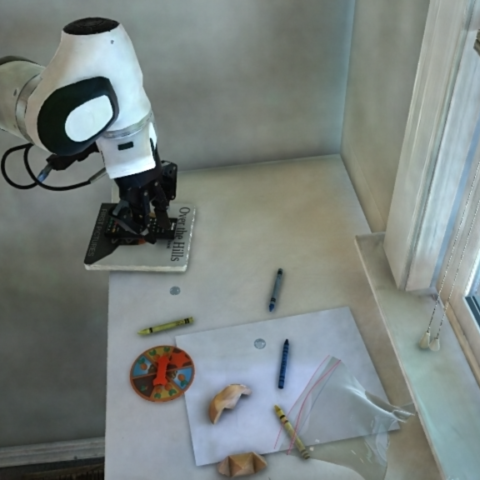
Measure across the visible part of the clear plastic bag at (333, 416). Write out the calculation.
Physical span: about 13.3 cm
Endpoints: (297, 400), (389, 443)
Apparent span = sqrt((389 - 297)^2 + (443 - 400)^2) = 102 px
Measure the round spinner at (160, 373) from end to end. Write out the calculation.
Physical span: about 9.8 cm
Endpoints: (130, 373), (195, 373)
Apparent span = 195 - 130 = 65 px
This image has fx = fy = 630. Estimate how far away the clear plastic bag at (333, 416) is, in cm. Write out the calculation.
Distance from the camera = focal length * physical span / apparent span = 630 * 13.3 / 102 = 82.1 cm
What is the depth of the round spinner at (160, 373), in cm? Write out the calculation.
Distance from the camera = focal length * physical span / apparent span = 630 * 9.8 / 65 = 95.0 cm
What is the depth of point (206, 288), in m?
1.062
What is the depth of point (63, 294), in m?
1.529
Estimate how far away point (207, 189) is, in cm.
124.2
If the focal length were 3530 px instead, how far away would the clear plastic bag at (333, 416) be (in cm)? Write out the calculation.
Distance from the camera = focal length * physical span / apparent span = 3530 * 13.3 / 102 = 460.3 cm
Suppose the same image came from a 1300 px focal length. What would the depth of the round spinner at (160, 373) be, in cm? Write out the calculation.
Distance from the camera = focal length * physical span / apparent span = 1300 * 9.8 / 65 = 196.0 cm
